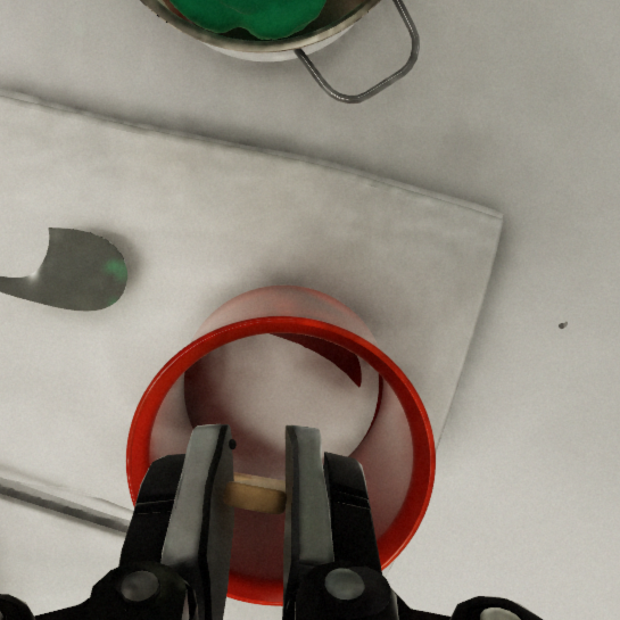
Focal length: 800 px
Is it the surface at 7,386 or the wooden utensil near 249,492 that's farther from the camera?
The surface at 7,386
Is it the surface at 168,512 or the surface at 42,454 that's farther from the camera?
The surface at 42,454
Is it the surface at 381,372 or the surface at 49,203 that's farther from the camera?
The surface at 49,203
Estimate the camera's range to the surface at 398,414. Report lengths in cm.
About 26.5 centimetres
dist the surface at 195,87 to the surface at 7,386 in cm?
About 13.4 centimetres
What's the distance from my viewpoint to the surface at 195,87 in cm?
About 28.9 centimetres
